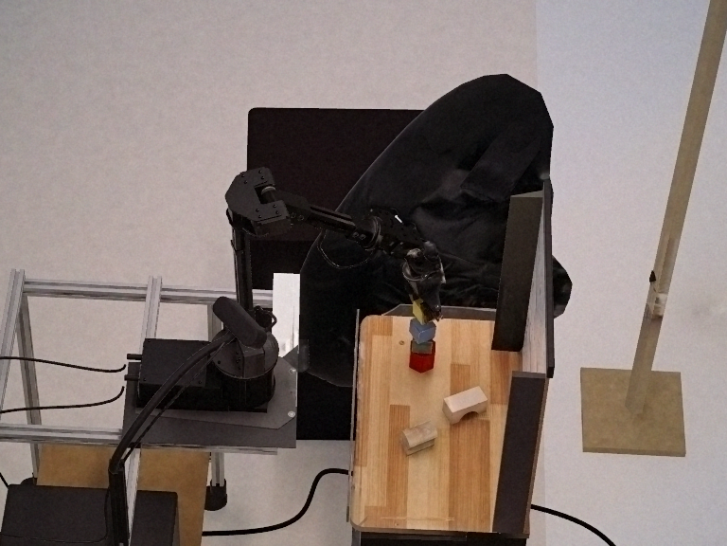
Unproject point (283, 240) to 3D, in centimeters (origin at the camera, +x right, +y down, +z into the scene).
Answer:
(-12.7, -5.2, 371.9)

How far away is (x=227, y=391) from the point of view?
3369mm

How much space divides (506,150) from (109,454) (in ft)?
2.698

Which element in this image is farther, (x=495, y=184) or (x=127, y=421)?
(x=495, y=184)

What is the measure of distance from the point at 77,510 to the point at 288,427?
1.100ft

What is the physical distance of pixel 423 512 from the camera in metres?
3.358

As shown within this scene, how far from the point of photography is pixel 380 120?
390.1 centimetres

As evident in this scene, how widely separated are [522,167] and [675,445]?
2.094 ft

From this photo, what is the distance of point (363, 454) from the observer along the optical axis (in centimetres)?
342.3

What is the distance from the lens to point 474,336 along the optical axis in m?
3.578

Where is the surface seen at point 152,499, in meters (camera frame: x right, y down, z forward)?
(-0.309, 0.331, 3.439)

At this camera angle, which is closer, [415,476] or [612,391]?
[415,476]

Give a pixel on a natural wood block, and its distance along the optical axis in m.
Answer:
(420, 433), 3.415 m

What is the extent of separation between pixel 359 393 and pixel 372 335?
0.382 feet

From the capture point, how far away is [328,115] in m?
3.906

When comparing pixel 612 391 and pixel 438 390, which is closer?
pixel 438 390

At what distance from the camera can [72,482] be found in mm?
3823

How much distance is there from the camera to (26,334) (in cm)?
366.4
